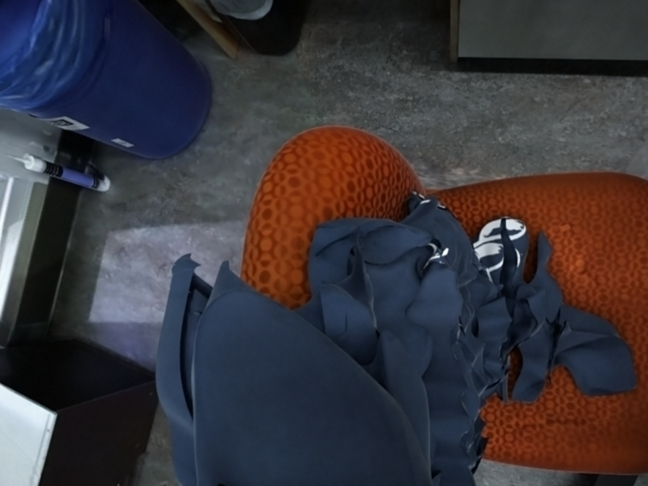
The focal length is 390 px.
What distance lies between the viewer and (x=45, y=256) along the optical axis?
1606 mm

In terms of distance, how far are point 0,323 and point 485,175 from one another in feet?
6.355

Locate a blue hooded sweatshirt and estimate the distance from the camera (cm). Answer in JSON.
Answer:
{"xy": [338, 395], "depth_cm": 14.2}

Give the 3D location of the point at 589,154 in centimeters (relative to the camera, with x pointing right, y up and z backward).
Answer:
(75.2, 25.1, -114.6)

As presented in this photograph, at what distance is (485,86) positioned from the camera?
124.8cm

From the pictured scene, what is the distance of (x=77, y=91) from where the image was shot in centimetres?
104.9

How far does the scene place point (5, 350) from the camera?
4.451ft

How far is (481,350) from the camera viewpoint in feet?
1.856

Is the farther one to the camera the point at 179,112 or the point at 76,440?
the point at 179,112

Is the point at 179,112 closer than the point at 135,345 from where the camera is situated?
Yes

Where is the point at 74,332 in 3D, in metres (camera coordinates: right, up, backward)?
(-1.063, -0.382, -1.643)

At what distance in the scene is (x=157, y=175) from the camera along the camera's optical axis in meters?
1.594

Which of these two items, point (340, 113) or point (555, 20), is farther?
point (340, 113)

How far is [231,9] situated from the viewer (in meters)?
1.228

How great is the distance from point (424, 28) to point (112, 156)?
1335mm

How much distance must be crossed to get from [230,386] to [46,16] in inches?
43.18

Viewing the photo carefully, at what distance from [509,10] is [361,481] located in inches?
43.33

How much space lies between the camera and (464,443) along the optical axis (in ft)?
1.276
